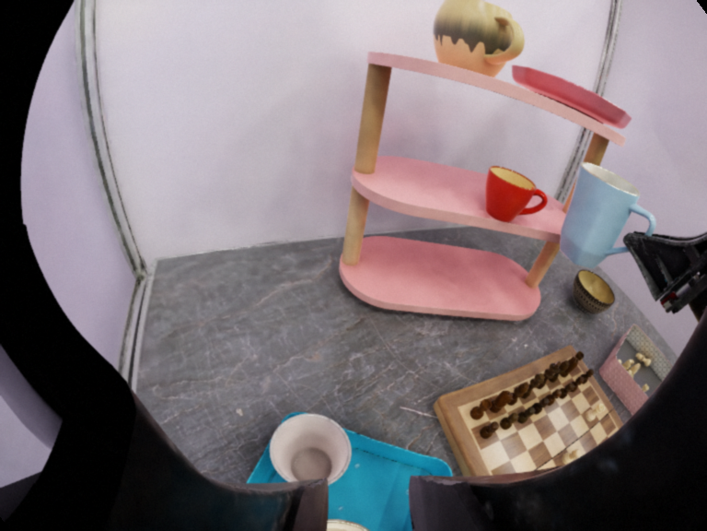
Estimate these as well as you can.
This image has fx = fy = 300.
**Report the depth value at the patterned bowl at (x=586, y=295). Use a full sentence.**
The camera's distance to the patterned bowl at (x=586, y=295) comes out to 481 mm.

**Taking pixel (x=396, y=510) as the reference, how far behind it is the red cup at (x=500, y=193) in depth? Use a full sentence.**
Relative to the camera, the red cup at (x=500, y=193) is deeper than pixel (x=396, y=510) by 73 mm.

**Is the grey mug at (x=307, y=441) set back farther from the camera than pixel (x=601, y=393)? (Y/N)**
N.

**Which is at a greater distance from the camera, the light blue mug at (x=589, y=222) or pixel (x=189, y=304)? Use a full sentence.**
Of the two, the light blue mug at (x=589, y=222) and pixel (x=189, y=304), the farther is pixel (x=189, y=304).

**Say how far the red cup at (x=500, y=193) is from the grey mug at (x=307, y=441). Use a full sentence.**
Measured in 3D, the distance from the red cup at (x=500, y=193) to the grey mug at (x=307, y=441) is 353 mm.

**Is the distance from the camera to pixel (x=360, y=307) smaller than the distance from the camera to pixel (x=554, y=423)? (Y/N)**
N.

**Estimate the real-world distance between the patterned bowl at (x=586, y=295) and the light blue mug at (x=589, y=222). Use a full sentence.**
A string stretched from the patterned bowl at (x=586, y=295) to the light blue mug at (x=589, y=222) would measure 327 mm.

